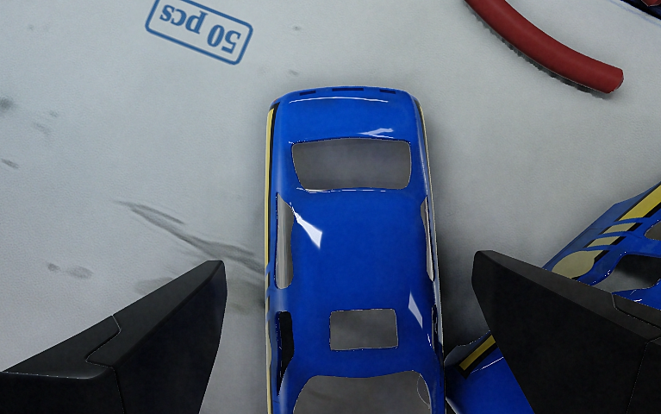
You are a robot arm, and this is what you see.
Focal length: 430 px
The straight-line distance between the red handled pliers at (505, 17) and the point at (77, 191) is 15.1 cm.
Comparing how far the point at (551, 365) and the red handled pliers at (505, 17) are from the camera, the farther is the red handled pliers at (505, 17).
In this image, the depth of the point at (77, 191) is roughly 13.7 cm.
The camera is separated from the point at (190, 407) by 8.2 cm.
